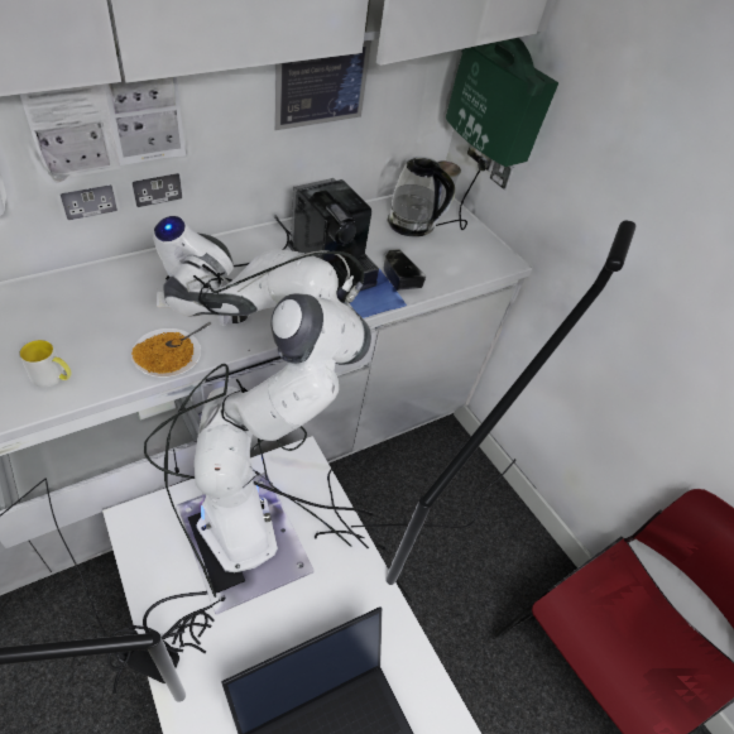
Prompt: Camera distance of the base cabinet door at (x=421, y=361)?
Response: 2.16 m, roughly.

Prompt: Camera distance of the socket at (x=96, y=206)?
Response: 1.69 m, roughly.

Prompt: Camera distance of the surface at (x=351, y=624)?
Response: 1.07 m, roughly.

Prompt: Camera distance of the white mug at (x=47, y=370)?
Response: 1.41 m, roughly.

